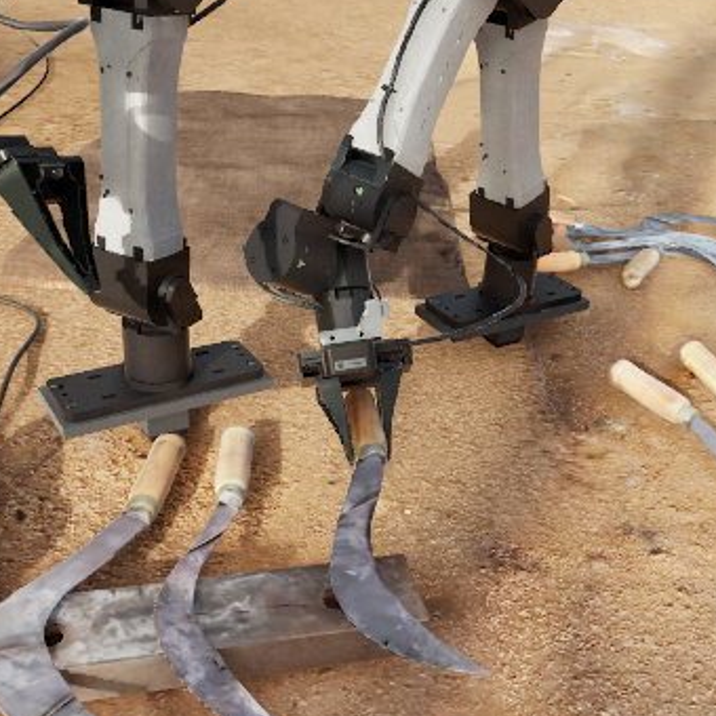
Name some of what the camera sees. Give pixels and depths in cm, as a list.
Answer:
- unground sickle (386, 613): 62.1 cm

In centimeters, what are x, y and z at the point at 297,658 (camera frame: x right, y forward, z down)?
(-4.4, 68.0, 22.3)

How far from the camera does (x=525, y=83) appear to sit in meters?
0.939

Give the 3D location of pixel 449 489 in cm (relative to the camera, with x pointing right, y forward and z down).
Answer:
(8.9, 89.2, 12.8)

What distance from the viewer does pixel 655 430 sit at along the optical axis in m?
1.003

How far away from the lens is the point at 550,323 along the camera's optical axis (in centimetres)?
120.0

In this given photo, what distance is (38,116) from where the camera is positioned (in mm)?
1819

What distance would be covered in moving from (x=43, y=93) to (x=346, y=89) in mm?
647

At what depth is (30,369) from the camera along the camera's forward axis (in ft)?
3.346

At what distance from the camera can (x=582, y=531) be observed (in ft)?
2.783

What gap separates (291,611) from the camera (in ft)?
2.269

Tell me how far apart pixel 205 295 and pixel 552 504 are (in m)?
0.544

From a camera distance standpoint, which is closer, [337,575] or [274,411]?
[337,575]

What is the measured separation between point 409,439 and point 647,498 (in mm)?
245

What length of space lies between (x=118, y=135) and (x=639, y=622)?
582mm

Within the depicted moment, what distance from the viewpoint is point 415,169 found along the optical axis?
2.801 ft

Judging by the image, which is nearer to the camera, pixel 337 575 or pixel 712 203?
pixel 337 575

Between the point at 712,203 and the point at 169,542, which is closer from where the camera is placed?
the point at 169,542
